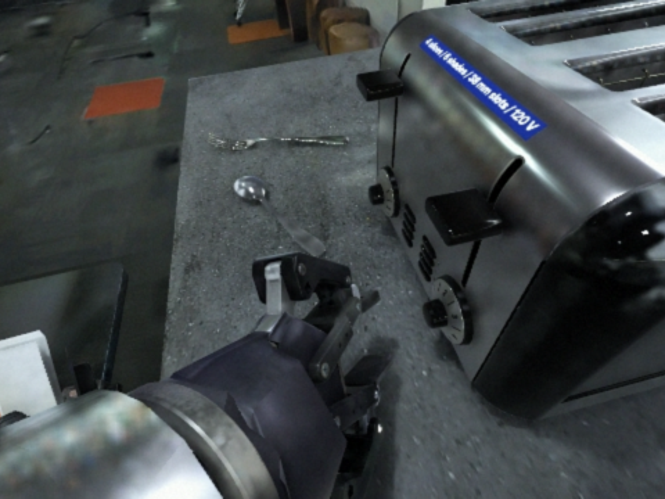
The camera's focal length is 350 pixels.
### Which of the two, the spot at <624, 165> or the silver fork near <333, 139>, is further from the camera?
The silver fork near <333, 139>.

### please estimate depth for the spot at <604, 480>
22.0 centimeters.

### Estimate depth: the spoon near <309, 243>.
36.6 centimeters.

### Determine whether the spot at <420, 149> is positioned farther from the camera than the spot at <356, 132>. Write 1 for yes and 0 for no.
0

